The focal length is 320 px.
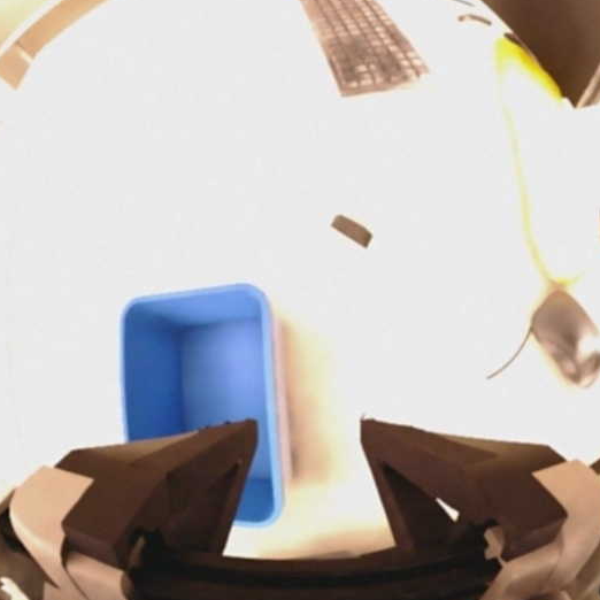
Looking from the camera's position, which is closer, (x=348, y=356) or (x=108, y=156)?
(x=348, y=356)

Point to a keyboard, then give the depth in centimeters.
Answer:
[353, 36], 33.0 centimeters

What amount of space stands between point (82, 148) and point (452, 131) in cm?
55.6

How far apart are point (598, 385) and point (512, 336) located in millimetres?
125

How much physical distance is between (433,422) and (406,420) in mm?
25

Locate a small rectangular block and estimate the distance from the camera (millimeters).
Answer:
(346, 228), 275 millimeters

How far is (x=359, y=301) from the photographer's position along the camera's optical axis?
275 millimetres

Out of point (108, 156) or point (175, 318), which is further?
point (108, 156)

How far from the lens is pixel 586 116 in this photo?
263 millimetres

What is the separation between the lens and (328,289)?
0.282m

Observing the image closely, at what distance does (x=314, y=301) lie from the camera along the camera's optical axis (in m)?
0.282

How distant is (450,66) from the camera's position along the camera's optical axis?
1.027ft

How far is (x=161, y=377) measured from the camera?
10.18 inches

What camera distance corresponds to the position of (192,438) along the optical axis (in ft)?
0.252

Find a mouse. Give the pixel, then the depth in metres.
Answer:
(553, 321), 0.216 metres

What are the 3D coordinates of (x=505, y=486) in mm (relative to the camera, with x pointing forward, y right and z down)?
(40, 36, 33)

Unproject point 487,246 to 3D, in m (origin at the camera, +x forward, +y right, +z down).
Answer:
(0.262, 0.178, -0.051)

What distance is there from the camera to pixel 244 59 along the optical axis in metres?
0.375

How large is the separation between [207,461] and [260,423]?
0.212 meters
